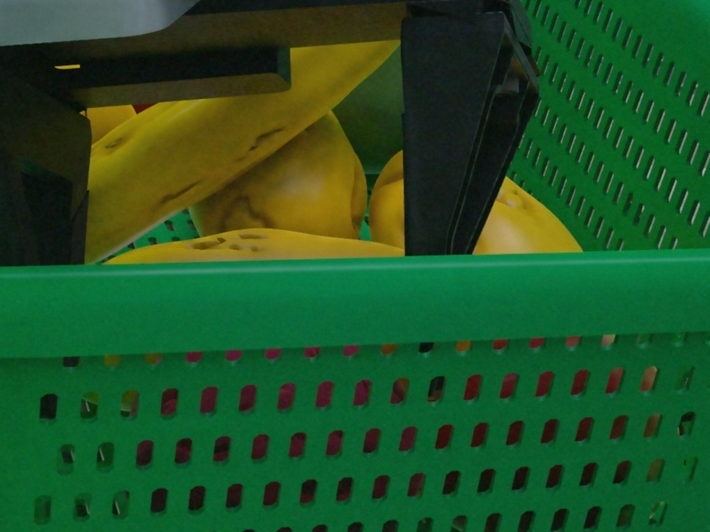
Prompt: In this picture, how far from the camera is the spot at 67,242? Use millimeters. Just the number.
Response: 448

Prompt: Can you tell if the spot at 247,195 is more than 290 millimeters away from the camera? Answer yes or no.
Response: Yes

Prompt: Estimate how far from the lens the spot at 288,207 is. Use millimeters. Just the number.
Response: 530

Prompt: From this vantage point, how far off is the spot at 74,25? Use millimeters. Just the number.
Response: 345

